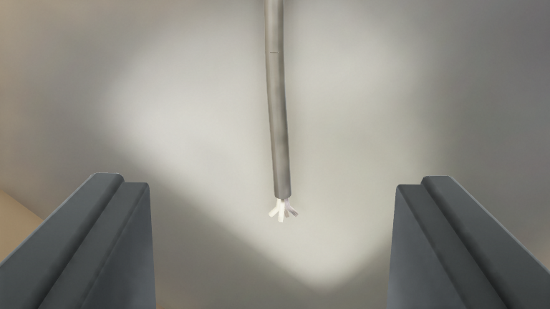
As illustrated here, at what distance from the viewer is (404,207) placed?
0.067 metres

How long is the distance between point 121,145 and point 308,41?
51 mm

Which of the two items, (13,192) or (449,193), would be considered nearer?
(449,193)

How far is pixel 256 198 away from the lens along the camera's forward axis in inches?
5.89

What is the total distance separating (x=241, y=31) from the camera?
0.427 ft

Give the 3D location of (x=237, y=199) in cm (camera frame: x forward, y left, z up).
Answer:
(15.0, 0.9, -1.1)

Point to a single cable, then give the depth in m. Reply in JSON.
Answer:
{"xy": [283, 207], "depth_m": 0.147}

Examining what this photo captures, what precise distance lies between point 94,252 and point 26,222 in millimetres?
105

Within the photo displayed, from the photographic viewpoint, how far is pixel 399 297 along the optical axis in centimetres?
6.9

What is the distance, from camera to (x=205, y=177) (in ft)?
0.482

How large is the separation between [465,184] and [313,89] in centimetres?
4.6

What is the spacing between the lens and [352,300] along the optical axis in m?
0.165

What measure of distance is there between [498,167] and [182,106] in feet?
0.256

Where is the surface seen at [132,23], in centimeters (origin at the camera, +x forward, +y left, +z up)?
(12.9, 3.1, 2.8)

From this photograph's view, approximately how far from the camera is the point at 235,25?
13.0cm

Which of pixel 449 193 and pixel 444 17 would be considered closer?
pixel 449 193

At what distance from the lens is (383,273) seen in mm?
161

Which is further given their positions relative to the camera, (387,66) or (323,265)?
(323,265)
